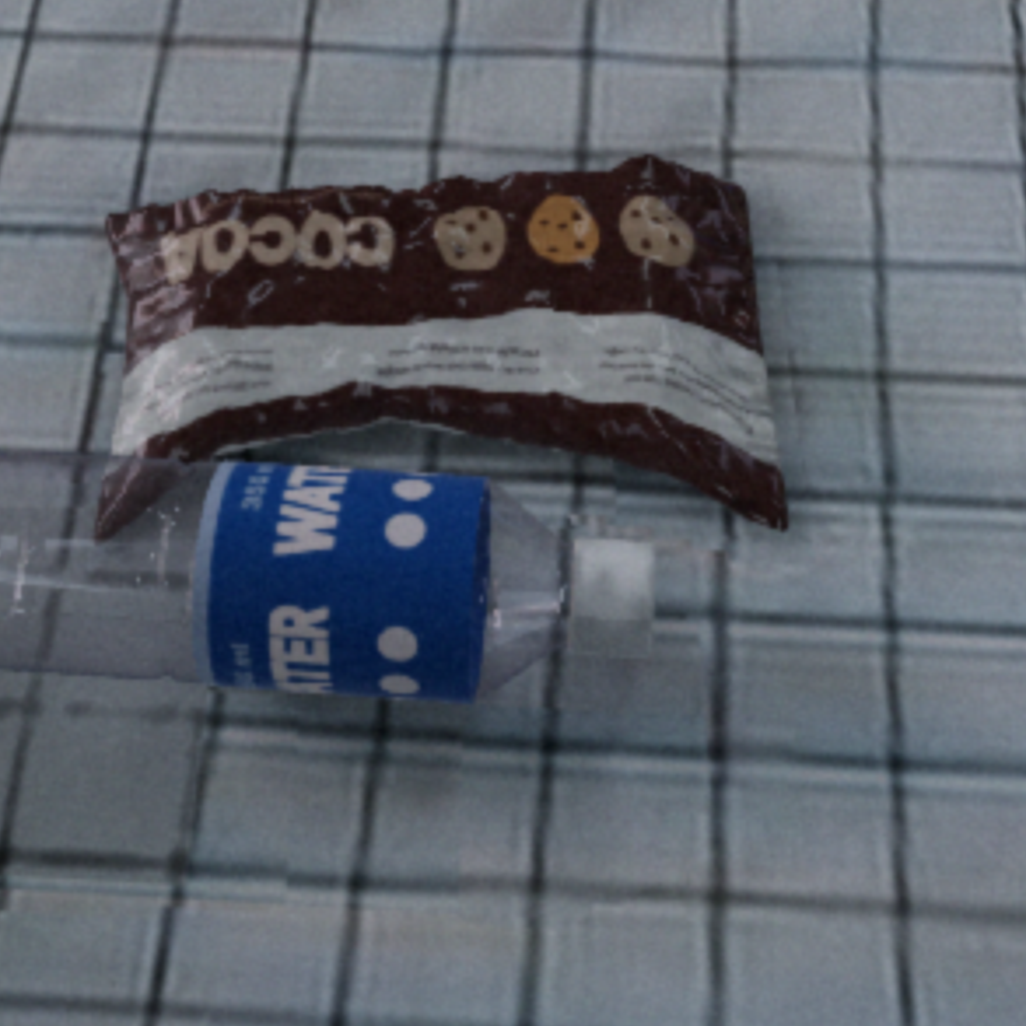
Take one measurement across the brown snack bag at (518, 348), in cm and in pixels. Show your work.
Actual size ≈ 19.1 cm
Endpoints: (126, 361), (762, 341)
Size in the image = sqrt((762 - 126)^2 + (361 - 341)^2) = 636 px
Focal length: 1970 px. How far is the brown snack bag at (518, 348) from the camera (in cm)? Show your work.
Depth = focal length * actual size / size in the image = 1970 * 19.1 / 636 = 59.2 cm
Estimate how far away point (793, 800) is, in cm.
52.6
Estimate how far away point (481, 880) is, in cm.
51.8
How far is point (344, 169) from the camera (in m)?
0.635
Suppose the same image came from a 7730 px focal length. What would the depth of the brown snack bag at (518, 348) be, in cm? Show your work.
Depth = focal length * actual size / size in the image = 7730 * 19.1 / 636 = 232.1 cm
